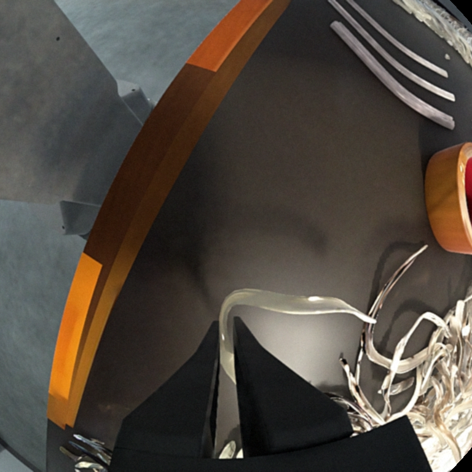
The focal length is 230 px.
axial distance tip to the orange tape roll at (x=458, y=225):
20 millimeters
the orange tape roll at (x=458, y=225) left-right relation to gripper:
right
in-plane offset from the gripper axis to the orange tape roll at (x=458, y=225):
right by 188 millimeters, up by 52 millimeters
